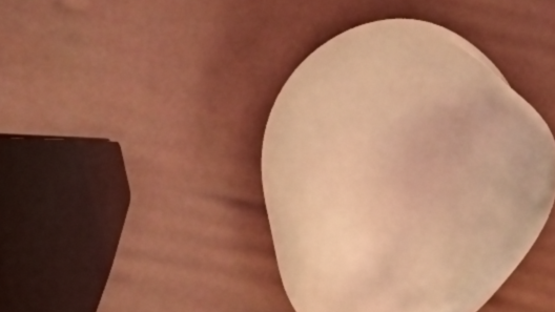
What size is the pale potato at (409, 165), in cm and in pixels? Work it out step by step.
Physical size ≈ 4.5 cm
Opposite edges: (285, 290), (501, 74)
Size in the image = √((501 - 285)² + (290 - 74)²) = 305 px
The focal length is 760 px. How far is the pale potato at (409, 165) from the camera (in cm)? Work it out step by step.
Distance from the camera = focal length · physical size / size in the image = 760 · 4.5 / 305 = 11.2 cm
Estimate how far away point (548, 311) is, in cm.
14.2
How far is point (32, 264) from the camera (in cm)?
7.9
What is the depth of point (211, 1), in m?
0.133
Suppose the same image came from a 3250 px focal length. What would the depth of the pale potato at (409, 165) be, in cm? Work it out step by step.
Distance from the camera = focal length · physical size / size in the image = 3250 · 4.5 / 305 = 48.0 cm
